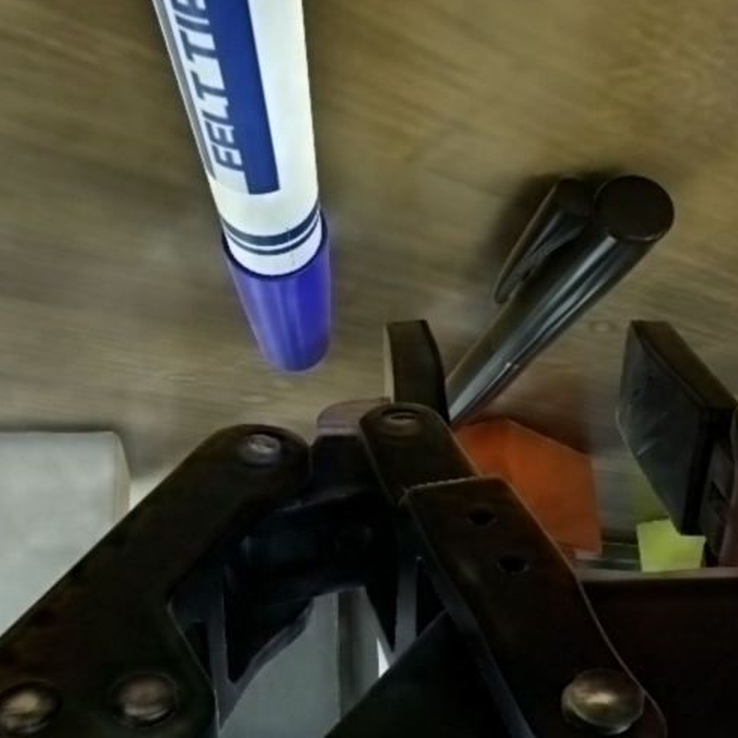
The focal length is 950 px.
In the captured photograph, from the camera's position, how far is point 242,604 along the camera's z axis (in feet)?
0.420

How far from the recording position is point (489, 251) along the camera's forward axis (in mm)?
168

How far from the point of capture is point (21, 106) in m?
0.123

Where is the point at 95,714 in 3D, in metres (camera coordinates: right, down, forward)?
(-0.023, 0.029, 0.080)

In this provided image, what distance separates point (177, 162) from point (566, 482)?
0.189 metres

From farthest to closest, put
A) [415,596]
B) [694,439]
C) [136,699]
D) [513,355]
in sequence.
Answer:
1. [513,355]
2. [694,439]
3. [415,596]
4. [136,699]

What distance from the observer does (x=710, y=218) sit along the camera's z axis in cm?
16.0

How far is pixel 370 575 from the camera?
0.129 meters

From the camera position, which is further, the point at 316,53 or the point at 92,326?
the point at 92,326

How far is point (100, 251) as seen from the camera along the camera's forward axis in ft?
0.532

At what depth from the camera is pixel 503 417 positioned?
0.268 metres

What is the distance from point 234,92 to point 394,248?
0.233 feet

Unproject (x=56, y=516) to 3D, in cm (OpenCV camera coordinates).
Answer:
(-8.2, 3.9, 25.0)

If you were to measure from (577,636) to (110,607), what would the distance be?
44 millimetres

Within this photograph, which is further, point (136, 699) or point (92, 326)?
point (92, 326)

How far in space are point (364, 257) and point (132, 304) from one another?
4.8 cm

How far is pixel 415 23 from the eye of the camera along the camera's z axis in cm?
11.1

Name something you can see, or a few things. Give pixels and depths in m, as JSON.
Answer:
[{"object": "black marker", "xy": [462, 393], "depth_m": 0.215}]
